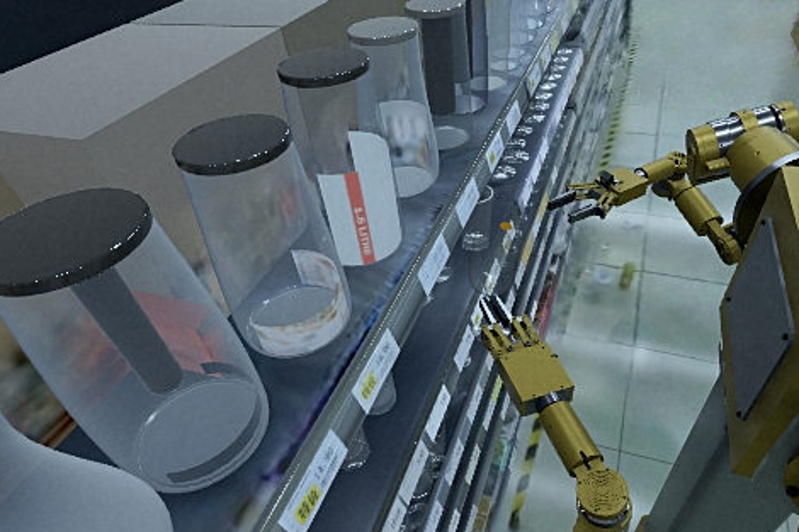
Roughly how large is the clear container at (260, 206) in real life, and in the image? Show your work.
Actual size ≈ 23.6 cm
Opposite edges: (221, 117), (309, 353)
Size in pixels = √((309 - 221)² + (353 - 117)²) = 252 px
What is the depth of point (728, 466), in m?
0.735
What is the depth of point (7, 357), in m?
0.423
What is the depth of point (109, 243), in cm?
30.2
